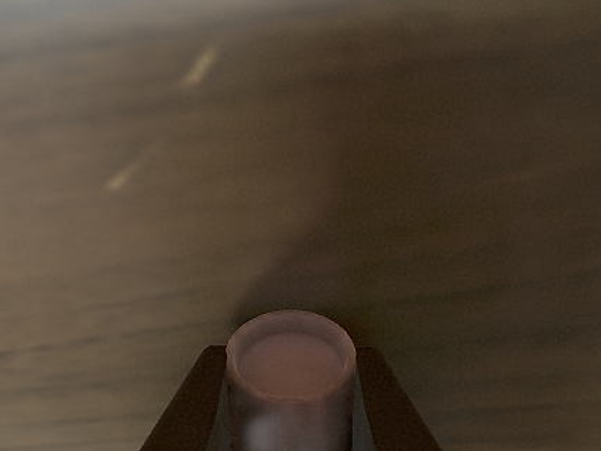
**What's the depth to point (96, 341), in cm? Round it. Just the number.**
11

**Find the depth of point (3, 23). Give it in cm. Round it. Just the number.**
9

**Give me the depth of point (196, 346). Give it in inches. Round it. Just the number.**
4

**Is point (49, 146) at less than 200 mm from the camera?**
yes

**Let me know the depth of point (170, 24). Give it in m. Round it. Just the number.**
0.09

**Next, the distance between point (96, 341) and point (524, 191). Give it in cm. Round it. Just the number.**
6

